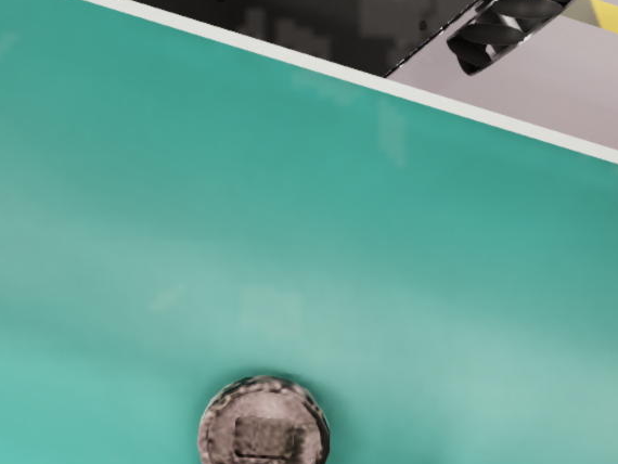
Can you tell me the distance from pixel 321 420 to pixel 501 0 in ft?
2.296

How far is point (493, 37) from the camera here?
2.132 ft

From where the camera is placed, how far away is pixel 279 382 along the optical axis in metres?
0.060

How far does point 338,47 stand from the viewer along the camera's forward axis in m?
0.517

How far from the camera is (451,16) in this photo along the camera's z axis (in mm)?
524

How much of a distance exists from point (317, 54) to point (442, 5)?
0.480 feet

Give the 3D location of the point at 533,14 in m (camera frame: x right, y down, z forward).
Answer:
(0.288, -0.277, 0.632)

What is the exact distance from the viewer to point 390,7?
517 mm

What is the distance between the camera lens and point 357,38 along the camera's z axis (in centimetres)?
51.7

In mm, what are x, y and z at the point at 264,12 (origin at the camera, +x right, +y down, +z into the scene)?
(-56, -237, 505)

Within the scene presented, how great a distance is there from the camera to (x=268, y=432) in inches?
2.46

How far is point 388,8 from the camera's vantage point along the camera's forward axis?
51.7 cm

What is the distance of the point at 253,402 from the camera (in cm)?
6.1

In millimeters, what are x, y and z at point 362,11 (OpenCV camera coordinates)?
(53, -237, 515)
